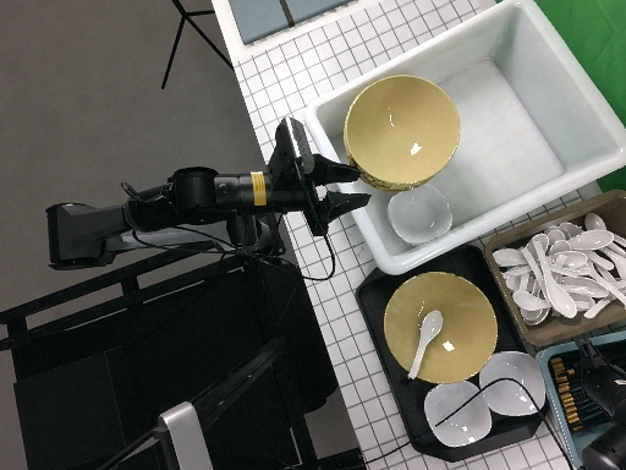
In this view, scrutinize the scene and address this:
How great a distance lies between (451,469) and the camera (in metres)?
0.703

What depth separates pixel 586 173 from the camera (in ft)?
1.983

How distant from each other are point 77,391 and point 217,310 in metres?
0.374

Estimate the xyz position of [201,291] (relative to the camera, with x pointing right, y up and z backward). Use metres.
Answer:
(-0.292, -0.148, -0.866)

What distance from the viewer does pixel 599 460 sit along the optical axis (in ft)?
1.314

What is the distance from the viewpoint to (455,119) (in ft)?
2.095

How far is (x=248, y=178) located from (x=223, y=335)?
0.553m

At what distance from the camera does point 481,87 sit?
78.7 cm

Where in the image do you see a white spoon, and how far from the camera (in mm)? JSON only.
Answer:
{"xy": [597, 239], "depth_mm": 676}

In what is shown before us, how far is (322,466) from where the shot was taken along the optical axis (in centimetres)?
74.3

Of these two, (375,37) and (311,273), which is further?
(375,37)

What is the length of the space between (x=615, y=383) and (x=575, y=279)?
0.814 feet

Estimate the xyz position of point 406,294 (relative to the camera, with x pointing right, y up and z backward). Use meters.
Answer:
(0.200, -0.127, -0.710)

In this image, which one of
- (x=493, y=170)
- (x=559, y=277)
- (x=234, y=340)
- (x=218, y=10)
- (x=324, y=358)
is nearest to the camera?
(x=559, y=277)

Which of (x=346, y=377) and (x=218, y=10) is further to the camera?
(x=218, y=10)

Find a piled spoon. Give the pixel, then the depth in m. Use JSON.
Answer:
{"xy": [580, 257], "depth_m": 0.659}

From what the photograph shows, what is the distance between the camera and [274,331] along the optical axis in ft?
2.742

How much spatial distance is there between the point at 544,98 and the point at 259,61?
2.228 ft

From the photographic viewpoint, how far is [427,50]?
2.214ft
